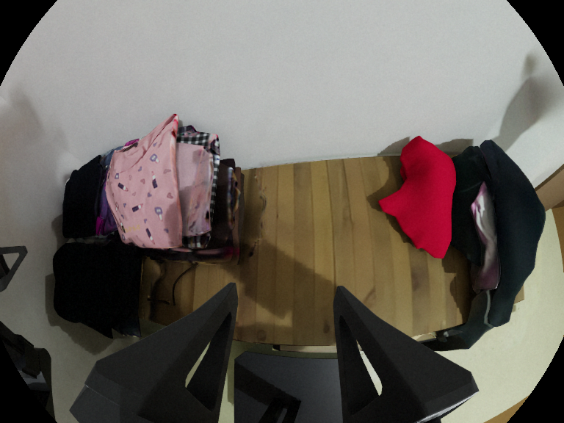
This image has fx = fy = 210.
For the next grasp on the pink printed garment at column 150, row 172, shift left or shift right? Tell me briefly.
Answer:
Easy: left.
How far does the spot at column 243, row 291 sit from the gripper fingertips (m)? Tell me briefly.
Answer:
The fingertips are 0.439m from the spot at column 243, row 291.
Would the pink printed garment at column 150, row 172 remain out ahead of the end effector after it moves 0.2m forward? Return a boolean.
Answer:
True
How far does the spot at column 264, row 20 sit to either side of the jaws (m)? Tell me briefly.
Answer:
Looks like 0.039m left.
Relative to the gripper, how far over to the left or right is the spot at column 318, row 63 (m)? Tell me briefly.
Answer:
I'd say 0.055m right.
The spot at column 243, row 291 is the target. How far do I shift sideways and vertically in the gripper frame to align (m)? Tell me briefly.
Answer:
It's 0.108m left and 0.304m down.
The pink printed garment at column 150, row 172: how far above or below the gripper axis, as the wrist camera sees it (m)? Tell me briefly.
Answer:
Shift 0.004m up to line up.
